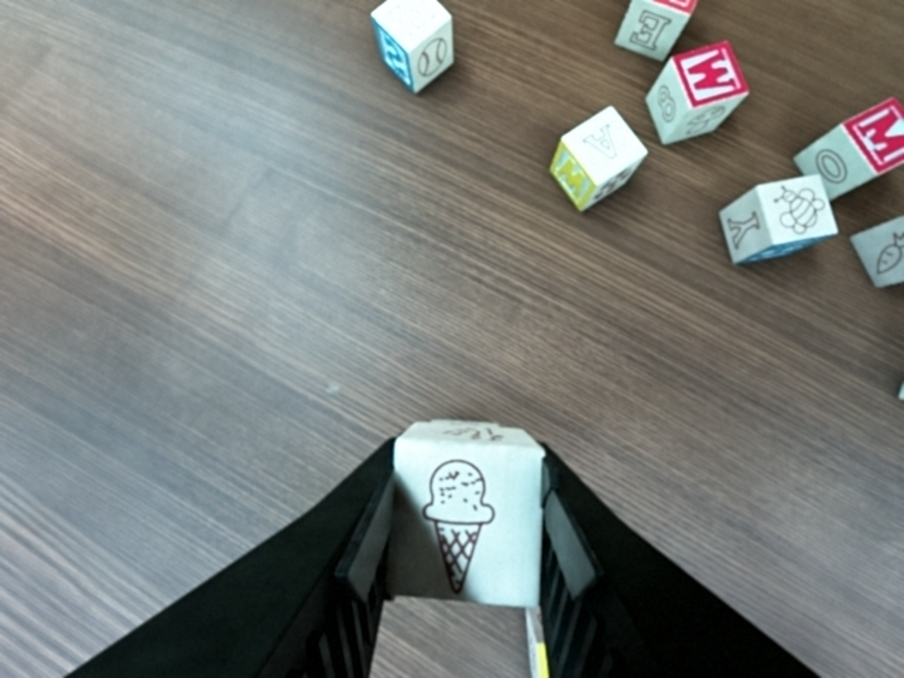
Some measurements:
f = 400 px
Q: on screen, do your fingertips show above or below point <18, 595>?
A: above
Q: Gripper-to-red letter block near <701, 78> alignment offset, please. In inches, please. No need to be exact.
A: 4 in to the right, 4 in up
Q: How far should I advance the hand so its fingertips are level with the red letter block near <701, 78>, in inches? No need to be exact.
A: about 7 in
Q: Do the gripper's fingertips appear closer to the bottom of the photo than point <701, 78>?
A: yes
